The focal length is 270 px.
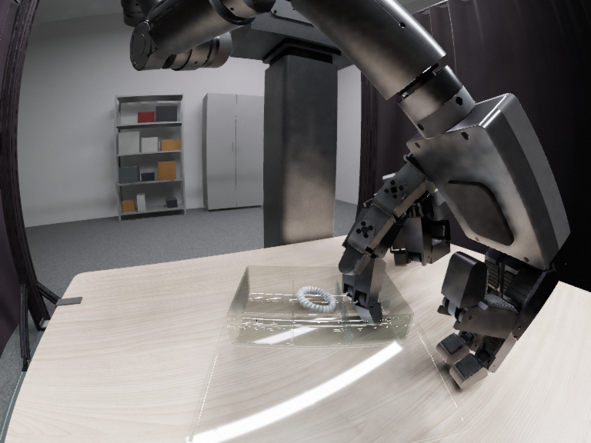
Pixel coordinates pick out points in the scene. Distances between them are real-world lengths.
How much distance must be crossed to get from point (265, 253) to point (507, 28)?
1897mm

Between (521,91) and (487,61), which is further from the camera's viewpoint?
(487,61)

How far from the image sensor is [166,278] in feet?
1.29

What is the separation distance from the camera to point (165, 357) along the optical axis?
22.0cm

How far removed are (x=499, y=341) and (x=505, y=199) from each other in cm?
13.2

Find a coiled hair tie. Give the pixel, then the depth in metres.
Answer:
(299, 294), 0.319 metres

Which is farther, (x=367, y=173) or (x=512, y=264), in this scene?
(x=367, y=173)

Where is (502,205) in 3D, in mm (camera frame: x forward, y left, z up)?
(121, -119, 9)

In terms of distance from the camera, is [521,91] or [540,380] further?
[521,91]

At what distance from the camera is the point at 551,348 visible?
186 mm

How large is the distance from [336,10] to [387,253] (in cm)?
48.1

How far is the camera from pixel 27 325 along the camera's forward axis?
72.3 centimetres

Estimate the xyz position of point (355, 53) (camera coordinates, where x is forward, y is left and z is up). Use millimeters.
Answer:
(128, -34, 95)

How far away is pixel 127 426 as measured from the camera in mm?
132

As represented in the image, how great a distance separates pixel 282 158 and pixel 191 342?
41.3 cm

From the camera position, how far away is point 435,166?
16.9 centimetres

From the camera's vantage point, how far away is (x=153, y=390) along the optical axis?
0.18 m

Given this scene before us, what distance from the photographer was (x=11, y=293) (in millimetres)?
880
